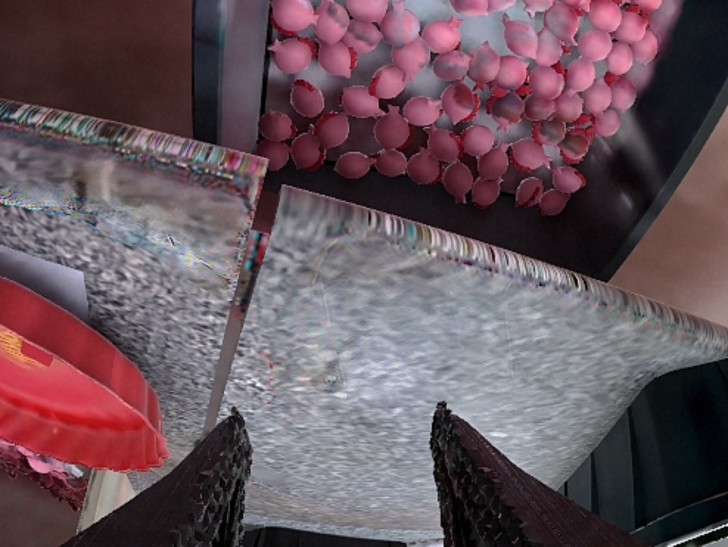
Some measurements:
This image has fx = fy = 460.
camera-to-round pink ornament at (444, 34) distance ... 32.8 cm
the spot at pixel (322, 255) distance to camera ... 20.1 cm
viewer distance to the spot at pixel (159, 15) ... 72.7 cm
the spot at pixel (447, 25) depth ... 32.6 cm
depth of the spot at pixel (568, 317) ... 23.9 cm
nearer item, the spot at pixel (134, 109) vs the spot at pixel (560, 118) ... The spot at pixel (560, 118)
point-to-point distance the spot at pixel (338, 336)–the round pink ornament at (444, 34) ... 25.1 cm
